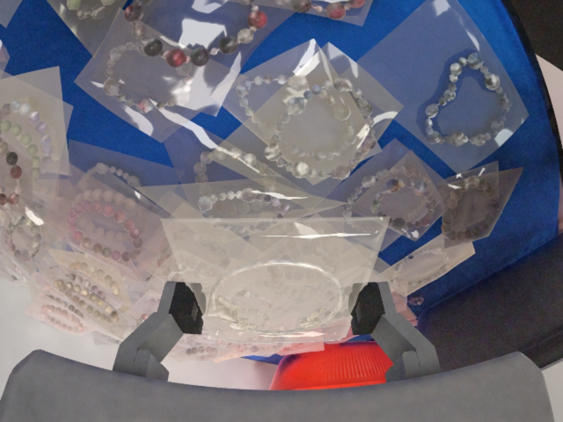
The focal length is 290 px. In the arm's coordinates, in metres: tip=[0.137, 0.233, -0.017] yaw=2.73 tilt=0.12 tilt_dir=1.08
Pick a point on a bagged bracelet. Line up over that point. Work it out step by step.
Bagged bracelet: at (402, 186)
Going straight down, the gripper lands at: (279, 185)
Offset right in the image: about 0.073 m
Offset up in the image: about 0.003 m
Image right, in the arm's axes = (cos(yaw), sin(yaw)) = (cos(2.73), sin(2.73)) = (-0.916, 0.400)
Image up, in the arm's axes = (-sin(yaw), cos(yaw)) = (-0.400, -0.916)
Move = offset right * image right + offset up * image up = 0.073 * (-0.916, 0.400) + 0.003 * (-0.400, -0.916) = (-0.068, 0.026) m
New position = tip + move = (0.137, 0.233) + (-0.068, 0.026) = (0.069, 0.259) m
Length of the move = sqrt((-0.068)^2 + 0.026^2) = 0.073 m
Lined up before the move (within 0.02 m)? 0.073 >= 0.02, so no
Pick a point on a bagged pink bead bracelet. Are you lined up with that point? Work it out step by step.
Bagged pink bead bracelet: at (108, 235)
Going straight down, the gripper lands at: (279, 185)
Offset right in the image: about -0.122 m
Offset up in the image: about -0.033 m
Image right, in the arm's axes = (cos(yaw), sin(yaw)) = (cos(2.73), sin(2.73)) = (-0.916, 0.400)
Image up, in the arm's axes = (-sin(yaw), cos(yaw)) = (-0.400, -0.916)
Move = offset right * image right + offset up * image up = -0.122 * (-0.916, 0.400) + (-0.033) * (-0.400, -0.916) = (0.125, -0.019) m
New position = tip + move = (0.137, 0.233) + (0.125, -0.019) = (0.262, 0.214) m
Length of the move = sqrt(0.125^2 + (-0.019)^2) = 0.126 m
Lined up (within 0.02 m)? 0.126 >= 0.02, so no
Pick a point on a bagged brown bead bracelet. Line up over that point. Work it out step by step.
Bagged brown bead bracelet: at (477, 193)
Going straight down, the gripper lands at: (279, 185)
Offset right in the image: about 0.136 m
Offset up in the image: about -0.003 m
Image right, in the arm's axes = (cos(yaw), sin(yaw)) = (cos(2.73), sin(2.73)) = (-0.916, 0.400)
Image up, in the arm's axes = (-sin(yaw), cos(yaw)) = (-0.400, -0.916)
Move = offset right * image right + offset up * image up = 0.136 * (-0.916, 0.400) + (-0.003) * (-0.400, -0.916) = (-0.123, 0.057) m
New position = tip + move = (0.137, 0.233) + (-0.123, 0.057) = (0.014, 0.290) m
Length of the move = sqrt((-0.123)^2 + 0.057^2) = 0.136 m
Lined up before the move (within 0.02 m)? 0.136 >= 0.02, so no
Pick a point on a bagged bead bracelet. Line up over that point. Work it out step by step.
Bagged bead bracelet: at (324, 108)
Going straight down, the gripper lands at: (279, 185)
Offset right in the image: about 0.021 m
Offset up in the image: about 0.050 m
Image right, in the arm's axes = (cos(yaw), sin(yaw)) = (cos(2.73), sin(2.73)) = (-0.916, 0.400)
Image up, in the arm's axes = (-sin(yaw), cos(yaw)) = (-0.400, -0.916)
Move = offset right * image right + offset up * image up = 0.021 * (-0.916, 0.400) + 0.050 * (-0.400, -0.916) = (-0.039, -0.037) m
New position = tip + move = (0.137, 0.233) + (-0.039, -0.037) = (0.098, 0.196) m
Length of the move = sqrt((-0.039)^2 + (-0.037)^2) = 0.054 m
Lined up before the move (within 0.02 m)? 0.054 >= 0.02, so no
